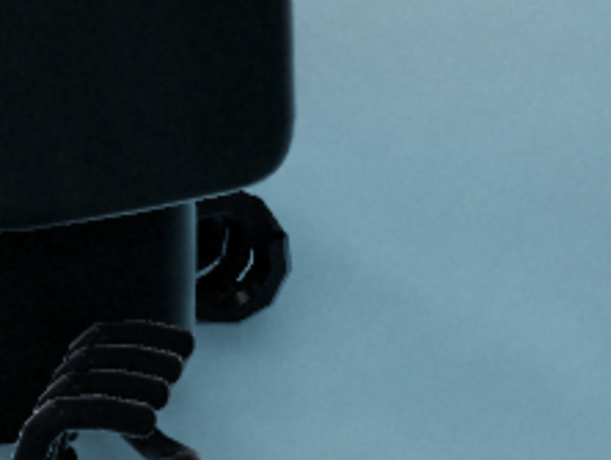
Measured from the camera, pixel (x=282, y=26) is 42.9 cm away.
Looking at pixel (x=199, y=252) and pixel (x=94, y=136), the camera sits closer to pixel (x=94, y=136).
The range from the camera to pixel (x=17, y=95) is 41.2 cm.
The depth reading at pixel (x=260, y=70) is 42.7 cm.
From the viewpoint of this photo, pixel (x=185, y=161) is 42.4 cm away.
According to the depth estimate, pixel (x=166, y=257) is 44.3 cm from the camera.
